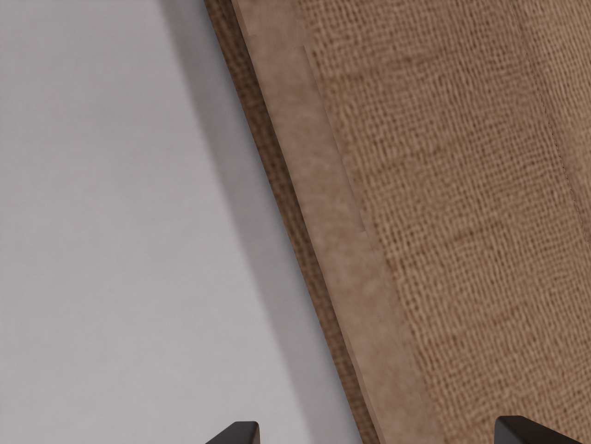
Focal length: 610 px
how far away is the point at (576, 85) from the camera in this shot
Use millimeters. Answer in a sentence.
The point at (576, 85) appears at a camera distance of 235 mm.
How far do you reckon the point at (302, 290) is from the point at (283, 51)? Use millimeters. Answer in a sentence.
The Euclidean distance from the point at (302, 290) to the point at (283, 51) measures 73 mm.
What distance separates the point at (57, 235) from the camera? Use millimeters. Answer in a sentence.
The distance between the lens and the point at (57, 235) is 168 mm.
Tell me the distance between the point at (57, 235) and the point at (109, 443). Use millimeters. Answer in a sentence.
Between the point at (57, 235) and the point at (109, 443), the distance is 59 mm.
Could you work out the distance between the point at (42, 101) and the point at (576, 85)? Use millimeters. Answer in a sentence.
In the real scene, the point at (42, 101) and the point at (576, 85) are separated by 191 mm, point to point.
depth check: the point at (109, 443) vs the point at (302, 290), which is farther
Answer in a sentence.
Checking the point at (109, 443) against the point at (302, 290), the farther from the camera turns out to be the point at (302, 290).
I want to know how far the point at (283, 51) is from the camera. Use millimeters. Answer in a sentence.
Relative to the camera, the point at (283, 51) sits at a depth of 175 mm.
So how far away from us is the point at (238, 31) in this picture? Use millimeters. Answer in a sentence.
The estimated depth of the point at (238, 31) from the camera is 183 mm.
